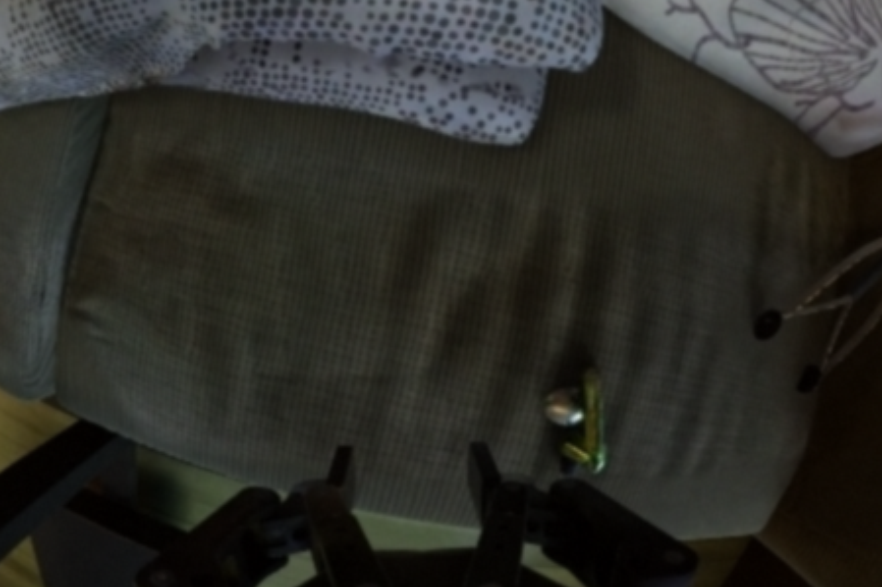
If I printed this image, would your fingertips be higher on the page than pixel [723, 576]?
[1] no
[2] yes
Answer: [2] yes
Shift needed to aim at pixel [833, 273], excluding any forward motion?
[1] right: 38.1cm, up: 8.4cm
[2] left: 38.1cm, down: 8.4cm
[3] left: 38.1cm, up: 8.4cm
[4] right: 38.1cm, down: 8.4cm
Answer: [1] right: 38.1cm, up: 8.4cm
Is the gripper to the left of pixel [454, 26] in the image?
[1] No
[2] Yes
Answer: [2] Yes
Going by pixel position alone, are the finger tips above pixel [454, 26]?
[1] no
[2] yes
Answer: [1] no
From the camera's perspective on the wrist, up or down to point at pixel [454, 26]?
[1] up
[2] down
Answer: [1] up
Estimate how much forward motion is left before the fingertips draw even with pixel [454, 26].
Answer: 0.7cm
